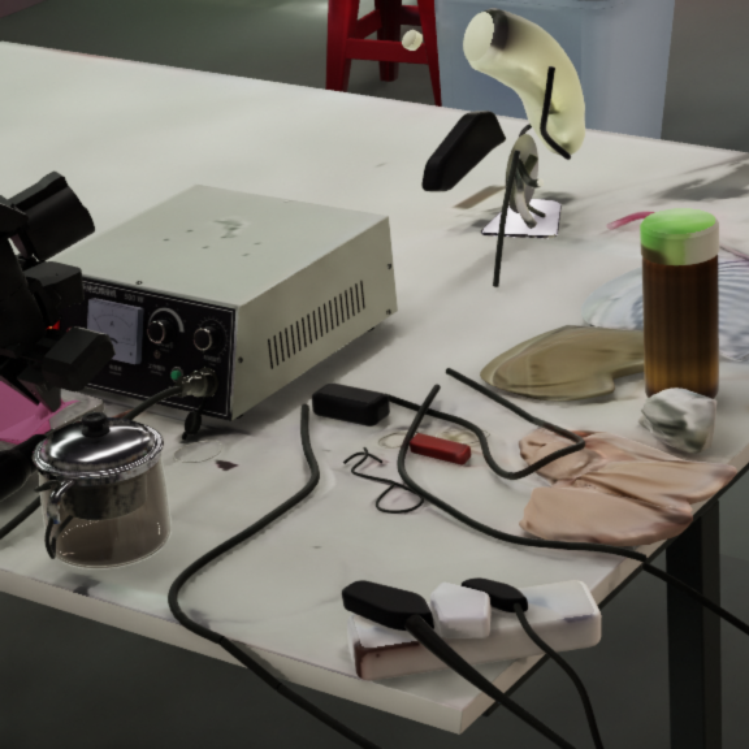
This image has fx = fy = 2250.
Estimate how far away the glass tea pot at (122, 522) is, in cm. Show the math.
Real size: about 10.8 cm
Edge pixels: (44, 522), (168, 506)
Apparent size = sqrt((168 - 44)^2 + (522 - 506)^2) = 125 px
Depth = focal length * real size / apparent size = 2250 * 10.8 / 125 = 194.4 cm
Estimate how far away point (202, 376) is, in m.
2.165
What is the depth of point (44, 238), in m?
2.045
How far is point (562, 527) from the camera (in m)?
1.948
